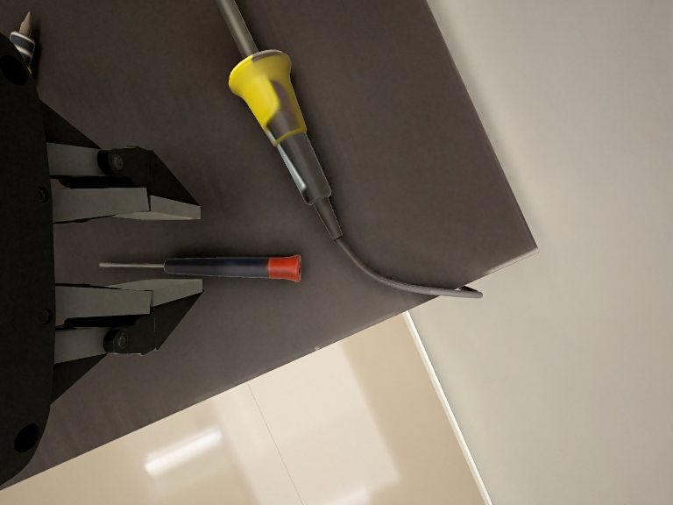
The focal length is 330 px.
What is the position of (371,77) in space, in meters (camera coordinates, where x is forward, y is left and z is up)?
(0.204, -0.022, 0.109)

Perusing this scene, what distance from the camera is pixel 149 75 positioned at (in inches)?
7.82

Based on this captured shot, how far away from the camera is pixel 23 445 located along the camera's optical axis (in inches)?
2.46

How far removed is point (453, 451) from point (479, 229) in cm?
100.4

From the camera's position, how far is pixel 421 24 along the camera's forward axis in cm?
20.5

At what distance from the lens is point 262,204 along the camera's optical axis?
20.2 centimetres

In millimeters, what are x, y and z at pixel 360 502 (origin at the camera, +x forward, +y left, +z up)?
(957, -71, -735)

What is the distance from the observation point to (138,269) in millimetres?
200

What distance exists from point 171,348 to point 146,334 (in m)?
0.097

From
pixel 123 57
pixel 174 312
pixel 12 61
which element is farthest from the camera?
pixel 123 57

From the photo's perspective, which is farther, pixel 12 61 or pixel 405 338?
pixel 405 338

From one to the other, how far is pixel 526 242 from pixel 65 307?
9.05 inches

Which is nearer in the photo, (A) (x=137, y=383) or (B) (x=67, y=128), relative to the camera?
(B) (x=67, y=128)

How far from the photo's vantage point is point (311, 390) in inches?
37.29

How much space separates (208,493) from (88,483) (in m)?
0.335

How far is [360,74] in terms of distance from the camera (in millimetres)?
204

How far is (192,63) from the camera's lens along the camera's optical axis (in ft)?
0.655
